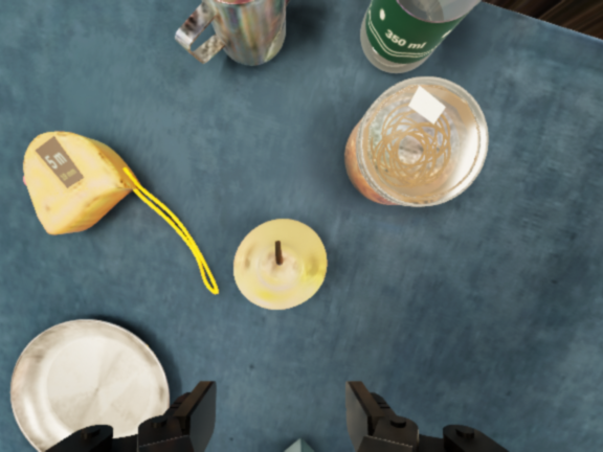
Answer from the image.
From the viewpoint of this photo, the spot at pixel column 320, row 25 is 25cm away.
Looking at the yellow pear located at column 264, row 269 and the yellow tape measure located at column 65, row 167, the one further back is the yellow tape measure.
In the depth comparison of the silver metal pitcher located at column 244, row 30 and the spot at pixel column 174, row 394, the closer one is the silver metal pitcher located at column 244, row 30.
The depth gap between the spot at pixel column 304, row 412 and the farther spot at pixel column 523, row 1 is 18cm.
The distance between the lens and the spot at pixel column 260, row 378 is 27cm.
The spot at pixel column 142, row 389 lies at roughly 26cm from the camera.
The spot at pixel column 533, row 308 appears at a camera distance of 27cm.
